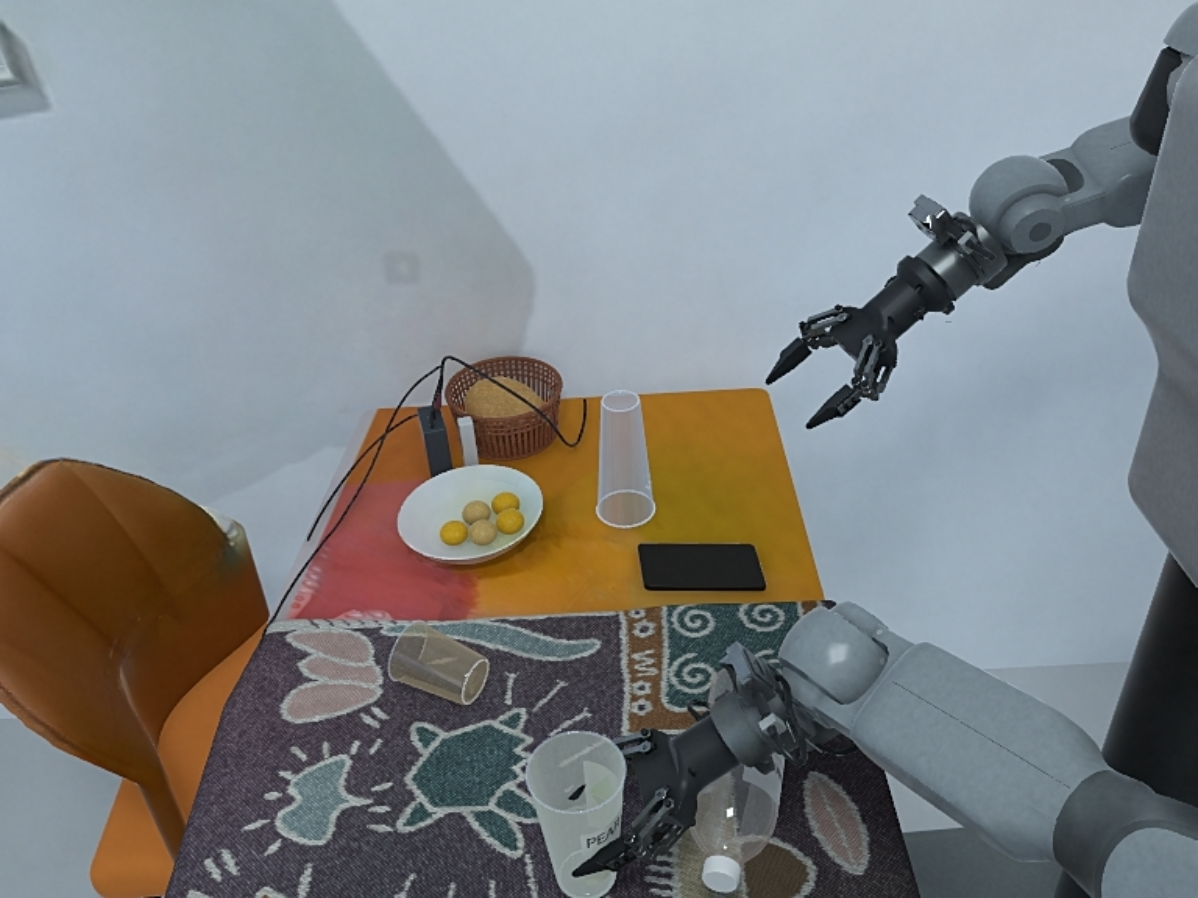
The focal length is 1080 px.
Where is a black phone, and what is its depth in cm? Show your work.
Position in the image: (671, 565)
Endpoints: (639, 566), (760, 566)
Apparent size = 760 - 639 = 121 px
Physical size ≈ 15.0 cm
Distance = focal length × physical size / apparent size = 1080 × 15.0 / 121 = 133.9 cm
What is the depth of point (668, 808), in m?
0.90
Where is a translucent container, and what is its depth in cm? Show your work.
Position in the image: (602, 774)
Endpoints: (536, 814), (620, 814)
Apparent size = 620 - 536 = 84 px
Physical size ≈ 7.1 cm
Distance = focal length × physical size / apparent size = 1080 × 7.1 / 84 = 91.3 cm
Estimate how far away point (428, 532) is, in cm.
143.1
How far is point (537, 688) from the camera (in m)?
1.20
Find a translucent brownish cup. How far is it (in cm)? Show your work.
Position in the image: (421, 661)
Endpoints: (393, 645), (486, 678)
Apparent size = √((486 - 393)² + (678 - 645)²) = 99 px
Physical size ≈ 10.9 cm
Distance = focal length × physical size / apparent size = 1080 × 10.9 / 99 = 118.9 cm
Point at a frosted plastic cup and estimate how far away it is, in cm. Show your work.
Position in the image: (623, 409)
Endpoints: (625, 389), (625, 528)
Apparent size = 528 - 389 = 139 px
Physical size ≈ 18.9 cm
Distance = focal length × physical size / apparent size = 1080 × 18.9 / 139 = 146.8 cm
